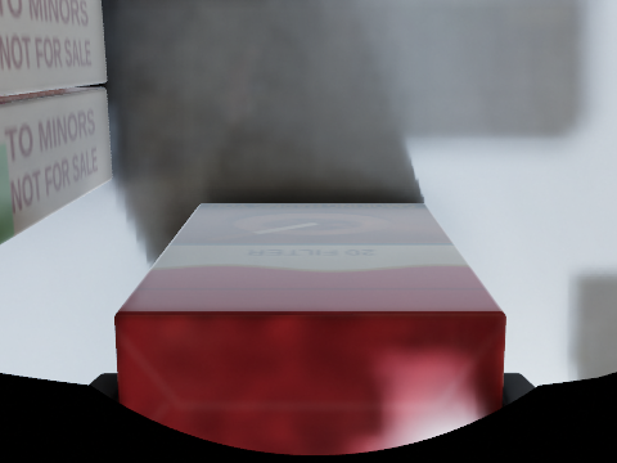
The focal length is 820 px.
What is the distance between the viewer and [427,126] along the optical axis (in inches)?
7.75

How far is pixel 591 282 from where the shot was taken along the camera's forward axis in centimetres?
20.4

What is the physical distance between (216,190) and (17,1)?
74 mm

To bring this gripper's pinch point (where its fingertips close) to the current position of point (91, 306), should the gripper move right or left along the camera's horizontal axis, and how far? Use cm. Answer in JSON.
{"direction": "left", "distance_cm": 5.4}

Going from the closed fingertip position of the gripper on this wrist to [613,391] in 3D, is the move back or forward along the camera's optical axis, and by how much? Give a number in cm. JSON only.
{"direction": "back", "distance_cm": 11.1}

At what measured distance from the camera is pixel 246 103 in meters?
0.20

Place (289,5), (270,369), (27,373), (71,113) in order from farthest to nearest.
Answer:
(27,373), (289,5), (71,113), (270,369)

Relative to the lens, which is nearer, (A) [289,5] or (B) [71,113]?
(B) [71,113]

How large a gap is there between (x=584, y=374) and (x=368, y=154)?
79 mm

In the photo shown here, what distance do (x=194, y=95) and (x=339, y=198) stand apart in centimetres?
4.3

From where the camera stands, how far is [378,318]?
0.12m

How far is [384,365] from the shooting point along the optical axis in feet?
0.38

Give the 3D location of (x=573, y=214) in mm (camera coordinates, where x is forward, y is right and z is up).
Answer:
(201, 65, 4)

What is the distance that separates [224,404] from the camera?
0.12m

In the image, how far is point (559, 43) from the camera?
19.2 centimetres

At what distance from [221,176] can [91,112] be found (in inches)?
1.37

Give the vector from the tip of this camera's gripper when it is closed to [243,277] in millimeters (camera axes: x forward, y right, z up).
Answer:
(5, -10, 19)

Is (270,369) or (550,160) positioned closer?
(270,369)

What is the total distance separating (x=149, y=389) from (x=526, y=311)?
4.63 inches

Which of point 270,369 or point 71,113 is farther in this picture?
point 71,113

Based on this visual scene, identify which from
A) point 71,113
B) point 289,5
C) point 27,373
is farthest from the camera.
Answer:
point 27,373

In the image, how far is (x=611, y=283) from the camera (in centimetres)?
20.4

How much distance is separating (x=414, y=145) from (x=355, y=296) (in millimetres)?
83

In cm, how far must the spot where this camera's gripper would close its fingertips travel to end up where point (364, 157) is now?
8.4

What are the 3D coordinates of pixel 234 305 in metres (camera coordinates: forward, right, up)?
(0.118, -0.011, -0.011)

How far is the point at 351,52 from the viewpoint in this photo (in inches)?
7.62

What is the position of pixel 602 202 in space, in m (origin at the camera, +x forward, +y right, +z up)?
(0.200, 0.072, 0.007)
